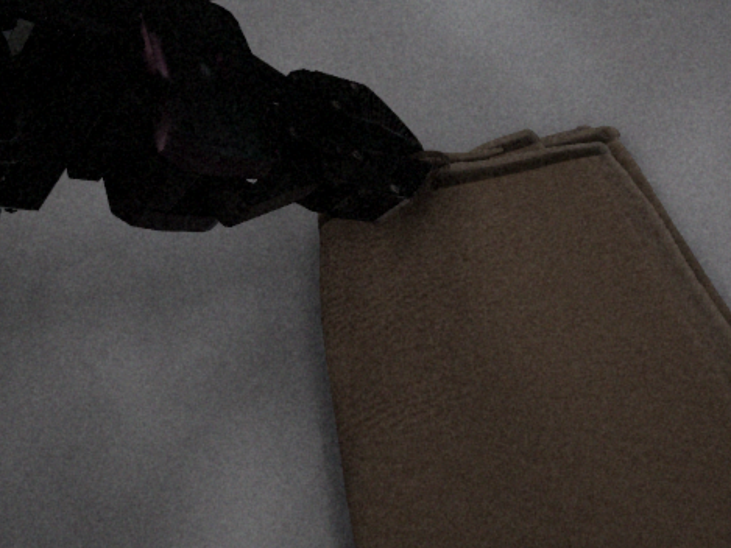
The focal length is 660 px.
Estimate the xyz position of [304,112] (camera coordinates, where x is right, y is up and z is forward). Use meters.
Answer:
(-0.029, 0.077, 0.318)

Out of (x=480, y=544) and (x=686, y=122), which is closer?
(x=480, y=544)

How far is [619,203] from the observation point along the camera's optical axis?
0.33 metres

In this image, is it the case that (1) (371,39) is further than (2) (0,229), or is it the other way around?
(1) (371,39)

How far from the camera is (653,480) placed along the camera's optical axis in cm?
22.9

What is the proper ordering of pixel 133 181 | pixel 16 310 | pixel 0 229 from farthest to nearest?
pixel 0 229 → pixel 16 310 → pixel 133 181

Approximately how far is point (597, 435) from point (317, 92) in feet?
0.66

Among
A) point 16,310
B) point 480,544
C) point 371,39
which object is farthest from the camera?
point 371,39

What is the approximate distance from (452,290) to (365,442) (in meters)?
0.09

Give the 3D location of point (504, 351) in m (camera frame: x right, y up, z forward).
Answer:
(0.060, -0.033, 0.283)

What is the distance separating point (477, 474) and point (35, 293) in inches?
12.72

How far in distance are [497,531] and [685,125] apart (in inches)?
10.94

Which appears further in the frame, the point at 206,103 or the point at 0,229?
the point at 0,229

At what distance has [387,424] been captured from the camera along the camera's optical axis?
0.27 metres

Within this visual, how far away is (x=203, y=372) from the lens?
1.148 ft

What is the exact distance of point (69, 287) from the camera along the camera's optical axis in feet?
1.42

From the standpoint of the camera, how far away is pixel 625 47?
18.16 inches

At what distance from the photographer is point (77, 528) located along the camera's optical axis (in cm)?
30.4

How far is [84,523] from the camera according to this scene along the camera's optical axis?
305mm

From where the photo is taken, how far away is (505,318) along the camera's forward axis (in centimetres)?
29.5

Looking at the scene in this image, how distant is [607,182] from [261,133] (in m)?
0.18

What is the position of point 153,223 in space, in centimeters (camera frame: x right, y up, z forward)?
(-8.3, 2.0, 26.7)
